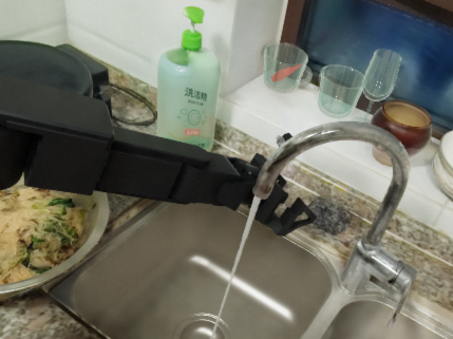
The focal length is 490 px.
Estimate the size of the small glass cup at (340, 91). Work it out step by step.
Physical span ≈ 11.4 cm
Edge pixels: (337, 118), (343, 65)
Span in pixels = √((343 − 337)² + (118 − 65)²) = 53 px
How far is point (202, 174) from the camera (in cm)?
67.7
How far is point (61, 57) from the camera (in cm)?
95.4
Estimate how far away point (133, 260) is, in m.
0.905
